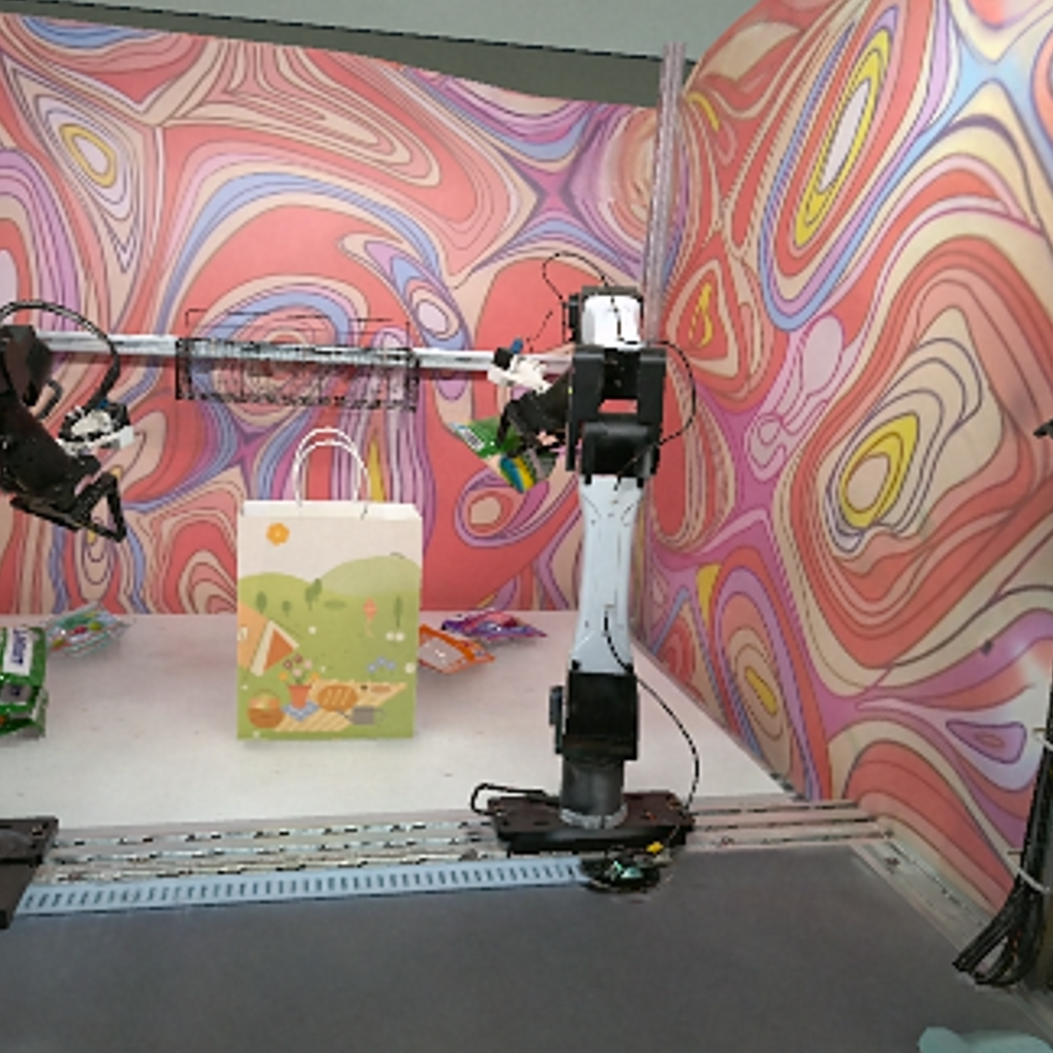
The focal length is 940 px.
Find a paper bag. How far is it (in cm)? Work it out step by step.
Location: (352, 632)
Opposite edges: (237, 585), (418, 585)
Span in the image = 418 - 237 = 181 px
Real span: about 20.6 cm
Depth = focal length * real span / span in the image = 940 * 20.6 / 181 = 107.0 cm
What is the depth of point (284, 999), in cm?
69.4
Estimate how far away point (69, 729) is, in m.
1.119
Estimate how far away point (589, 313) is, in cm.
105.1
